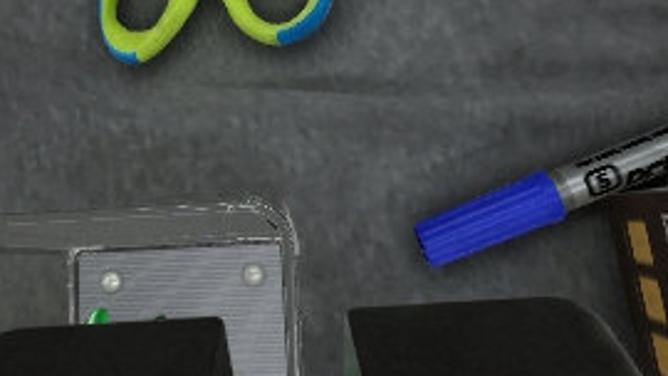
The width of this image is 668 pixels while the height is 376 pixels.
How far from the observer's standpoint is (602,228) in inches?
8.61

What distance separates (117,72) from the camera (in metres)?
0.232

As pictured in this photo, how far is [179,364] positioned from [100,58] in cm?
21.1

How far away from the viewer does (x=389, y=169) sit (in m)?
0.225

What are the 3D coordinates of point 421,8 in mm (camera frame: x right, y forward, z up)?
(31, 225, 65)

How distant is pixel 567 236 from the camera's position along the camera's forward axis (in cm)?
21.9

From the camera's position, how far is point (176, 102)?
0.230 meters

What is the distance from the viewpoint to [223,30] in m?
0.229

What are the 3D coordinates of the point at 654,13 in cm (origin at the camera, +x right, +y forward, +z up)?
(10.8, 21.8, 6.0)

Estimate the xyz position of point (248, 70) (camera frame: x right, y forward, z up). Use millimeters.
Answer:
(-32, 228, 44)

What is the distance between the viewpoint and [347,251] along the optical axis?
223 mm

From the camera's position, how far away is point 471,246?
0.681 ft

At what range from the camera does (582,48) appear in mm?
218
